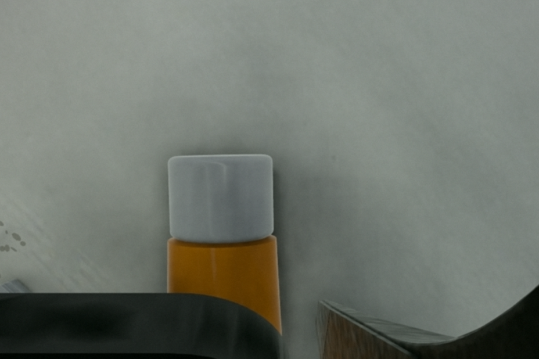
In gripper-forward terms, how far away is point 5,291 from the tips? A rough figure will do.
roughly 1 cm
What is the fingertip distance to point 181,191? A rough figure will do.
roughly 3 cm
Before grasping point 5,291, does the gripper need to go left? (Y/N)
Y
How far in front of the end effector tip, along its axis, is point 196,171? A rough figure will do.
roughly 2 cm
